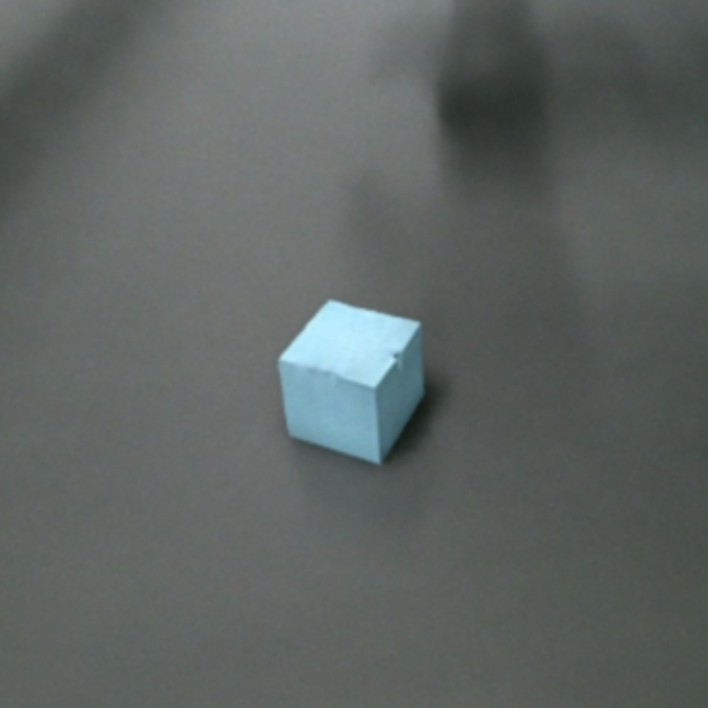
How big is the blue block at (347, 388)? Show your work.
True size ≈ 8.1 cm
Opposite edges: (329, 447), (371, 310)
Size in pixels = √((371 - 329)² + (447 - 310)²) = 143 px
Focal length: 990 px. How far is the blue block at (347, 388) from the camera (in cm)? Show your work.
Distance from the camera = focal length · true size / size in pixels = 990 · 8.1 / 143 = 56.1 cm
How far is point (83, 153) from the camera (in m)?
0.867
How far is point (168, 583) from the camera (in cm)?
50.4
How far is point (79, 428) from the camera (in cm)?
59.7
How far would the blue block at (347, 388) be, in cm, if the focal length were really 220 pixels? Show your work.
Distance from the camera = focal length · true size / size in pixels = 220 · 8.1 / 143 = 12.5 cm
